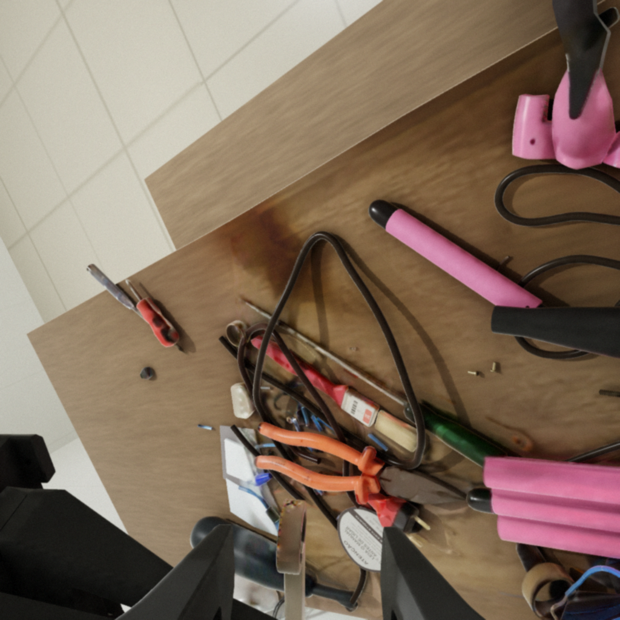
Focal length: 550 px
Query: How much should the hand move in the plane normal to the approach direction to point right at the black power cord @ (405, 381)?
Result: Right by 7.0cm, then down by 10.5cm
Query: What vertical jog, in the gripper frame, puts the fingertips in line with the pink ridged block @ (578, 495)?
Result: Down by 15.6cm
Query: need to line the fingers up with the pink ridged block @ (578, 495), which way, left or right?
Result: Right
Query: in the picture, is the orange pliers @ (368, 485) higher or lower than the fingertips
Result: Higher
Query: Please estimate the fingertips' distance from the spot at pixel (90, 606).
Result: Approx. 8.0cm
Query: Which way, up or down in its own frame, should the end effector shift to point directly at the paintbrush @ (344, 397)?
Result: Down
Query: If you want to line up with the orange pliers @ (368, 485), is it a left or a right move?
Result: Right
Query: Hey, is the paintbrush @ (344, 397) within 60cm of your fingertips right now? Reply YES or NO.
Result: YES
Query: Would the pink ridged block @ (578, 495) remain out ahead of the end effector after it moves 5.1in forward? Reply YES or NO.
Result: YES
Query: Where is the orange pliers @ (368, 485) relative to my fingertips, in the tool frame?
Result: Right by 4.8cm, then down by 22.2cm, then forward by 32.6cm
